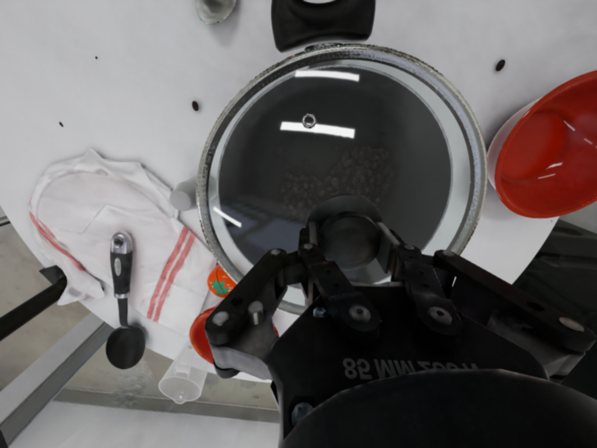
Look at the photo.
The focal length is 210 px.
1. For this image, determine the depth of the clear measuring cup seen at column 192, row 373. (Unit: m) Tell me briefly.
Roughly 0.414 m from the viewpoint.
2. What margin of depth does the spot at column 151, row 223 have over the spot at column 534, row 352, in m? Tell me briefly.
0.281 m behind.
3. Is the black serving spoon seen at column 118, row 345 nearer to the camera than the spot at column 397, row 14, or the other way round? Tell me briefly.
The spot at column 397, row 14 is nearer.
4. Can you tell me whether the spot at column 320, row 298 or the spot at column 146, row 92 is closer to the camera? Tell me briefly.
the spot at column 320, row 298
